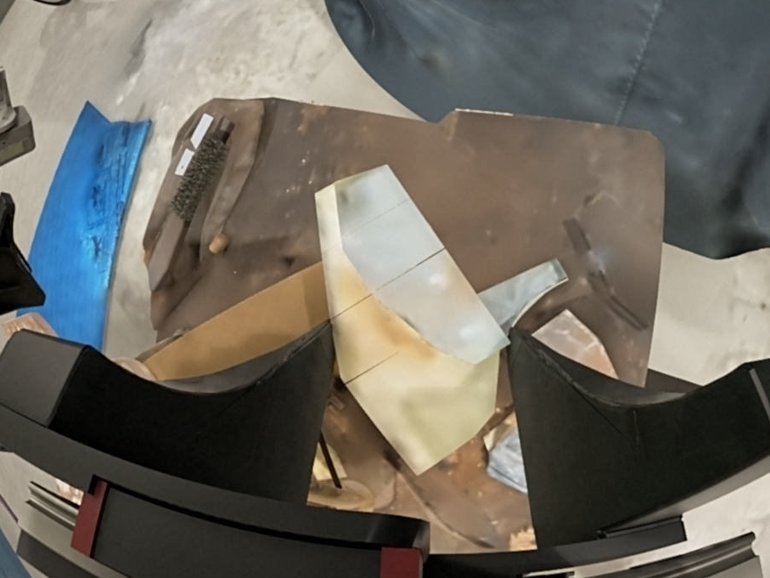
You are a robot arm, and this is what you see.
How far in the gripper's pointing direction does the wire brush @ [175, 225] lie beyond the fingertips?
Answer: About 178 mm.
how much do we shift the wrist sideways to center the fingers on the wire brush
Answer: Around 256 mm to the left.
